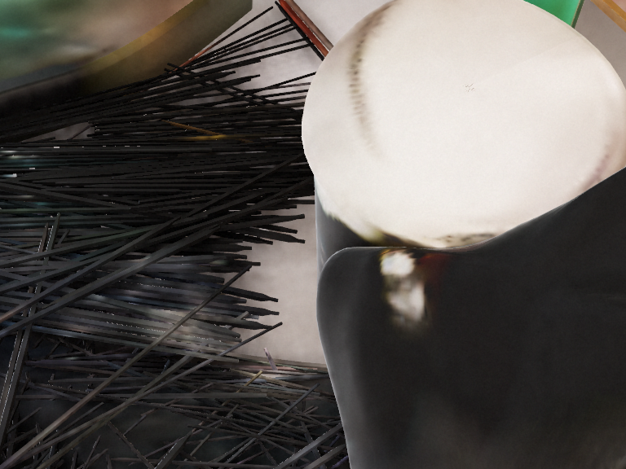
which nearer the spot at pixel 480,391 vs the spot at pixel 208,333: spot at pixel 480,391
which nearer the spot at pixel 317,50 vs the spot at pixel 439,109: spot at pixel 439,109
which nearer the spot at pixel 156,258 vs the spot at pixel 136,89: spot at pixel 156,258
distance between the spot at pixel 480,391 and the spot at pixel 208,333 (cm): 9.2
